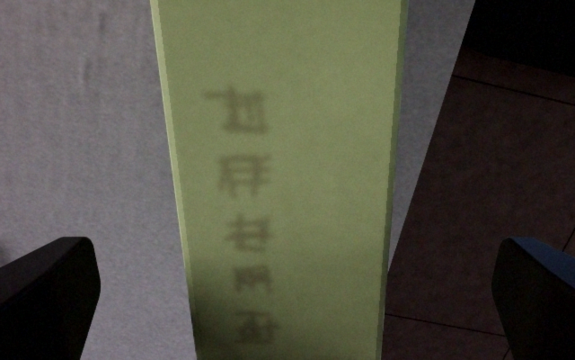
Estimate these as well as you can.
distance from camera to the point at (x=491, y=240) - 1134 millimeters
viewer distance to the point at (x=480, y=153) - 1043 millimeters
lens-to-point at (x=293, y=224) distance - 69 millimeters
